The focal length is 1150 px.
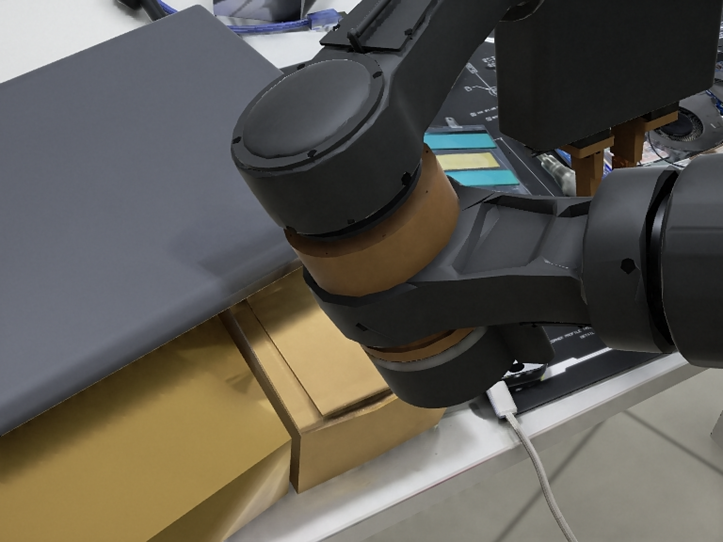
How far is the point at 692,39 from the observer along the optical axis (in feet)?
2.17

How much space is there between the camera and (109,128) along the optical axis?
0.69 m

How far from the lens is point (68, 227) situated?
63.0 centimetres

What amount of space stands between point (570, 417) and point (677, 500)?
1.05m

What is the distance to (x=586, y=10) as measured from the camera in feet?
1.98

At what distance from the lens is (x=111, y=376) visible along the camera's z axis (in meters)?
0.60

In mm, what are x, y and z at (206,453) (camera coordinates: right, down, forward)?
(-77, 91, 573)

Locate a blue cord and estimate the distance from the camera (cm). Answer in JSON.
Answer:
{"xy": [327, 20], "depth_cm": 91.7}

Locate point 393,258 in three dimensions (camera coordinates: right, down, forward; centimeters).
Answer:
(1.2, -0.5, 42.4)

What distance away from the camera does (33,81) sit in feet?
2.34

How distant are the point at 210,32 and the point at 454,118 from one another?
197mm

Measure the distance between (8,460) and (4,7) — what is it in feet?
1.54

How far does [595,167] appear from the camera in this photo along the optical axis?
0.68 m

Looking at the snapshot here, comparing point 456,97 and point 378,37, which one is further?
point 456,97

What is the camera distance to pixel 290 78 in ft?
1.41

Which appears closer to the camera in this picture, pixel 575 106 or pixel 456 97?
pixel 575 106

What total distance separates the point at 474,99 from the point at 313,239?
0.47 m

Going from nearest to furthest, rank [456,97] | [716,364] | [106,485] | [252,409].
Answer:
1. [716,364]
2. [106,485]
3. [252,409]
4. [456,97]

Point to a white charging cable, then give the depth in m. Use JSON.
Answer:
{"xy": [504, 405], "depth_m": 0.659}
